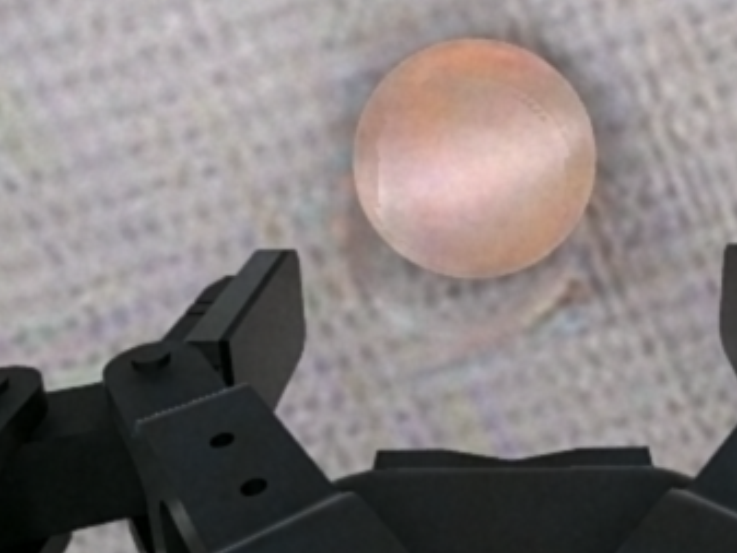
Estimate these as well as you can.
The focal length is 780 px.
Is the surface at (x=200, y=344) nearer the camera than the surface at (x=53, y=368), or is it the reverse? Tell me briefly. Pretty sure it's the surface at (x=200, y=344).
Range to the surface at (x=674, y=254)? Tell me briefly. The surface at (x=674, y=254) sits about 222 millimetres away.
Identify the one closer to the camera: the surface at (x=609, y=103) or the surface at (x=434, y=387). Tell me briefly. The surface at (x=609, y=103).
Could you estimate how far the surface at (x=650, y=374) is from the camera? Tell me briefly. That's 240 millimetres.
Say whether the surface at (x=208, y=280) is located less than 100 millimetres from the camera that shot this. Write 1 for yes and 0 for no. 0
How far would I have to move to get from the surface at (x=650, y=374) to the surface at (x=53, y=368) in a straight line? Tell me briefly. Straight line: 186 millimetres.
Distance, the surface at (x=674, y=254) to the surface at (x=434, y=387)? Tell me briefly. I get 86 millimetres.
